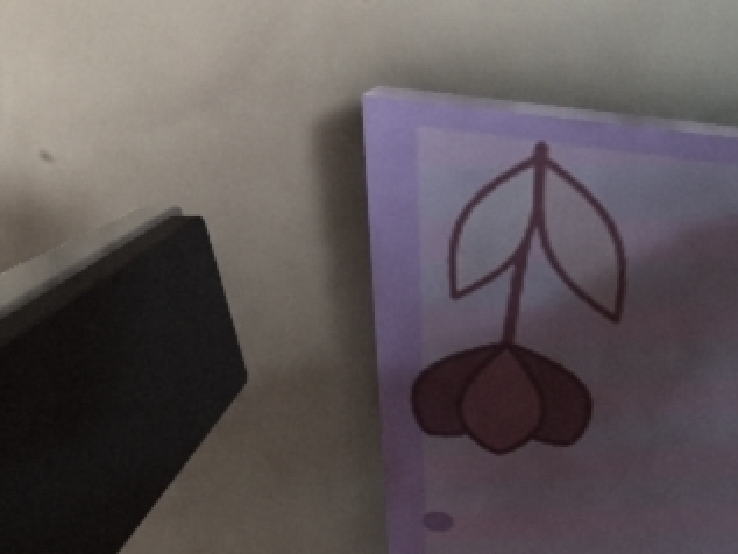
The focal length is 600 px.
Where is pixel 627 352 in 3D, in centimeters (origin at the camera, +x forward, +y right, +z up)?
(9.1, 4.3, -1.3)

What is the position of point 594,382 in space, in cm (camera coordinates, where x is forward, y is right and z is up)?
(9.5, 3.9, -1.8)

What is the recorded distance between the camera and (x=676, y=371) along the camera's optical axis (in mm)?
90

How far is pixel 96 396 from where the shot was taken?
0.06 m

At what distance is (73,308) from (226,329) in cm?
2.3

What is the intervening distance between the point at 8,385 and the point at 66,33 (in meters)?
0.08

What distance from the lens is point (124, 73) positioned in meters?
0.11

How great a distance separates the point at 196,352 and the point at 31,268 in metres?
0.02

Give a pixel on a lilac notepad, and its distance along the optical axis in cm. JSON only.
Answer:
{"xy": [552, 452], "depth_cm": 10.4}

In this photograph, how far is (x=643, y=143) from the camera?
0.08 metres

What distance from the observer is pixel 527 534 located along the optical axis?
0.11m

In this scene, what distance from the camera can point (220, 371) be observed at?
0.262ft

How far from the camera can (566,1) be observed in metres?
0.09

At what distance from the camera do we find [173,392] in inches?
2.82
